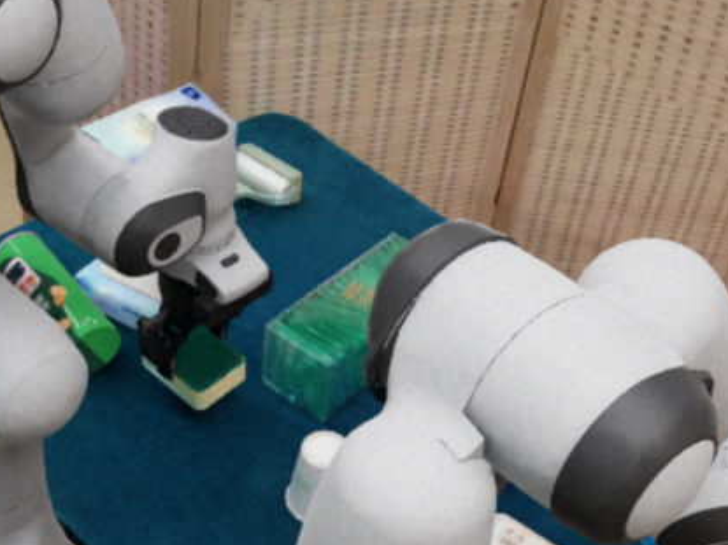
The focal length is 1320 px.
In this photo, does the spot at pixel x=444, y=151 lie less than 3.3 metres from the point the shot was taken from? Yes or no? Yes
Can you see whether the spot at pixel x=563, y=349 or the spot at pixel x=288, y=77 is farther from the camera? spot at pixel x=288, y=77
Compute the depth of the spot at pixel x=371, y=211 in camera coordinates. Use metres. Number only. 1.86
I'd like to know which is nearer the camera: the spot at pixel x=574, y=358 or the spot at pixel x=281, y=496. spot at pixel x=574, y=358
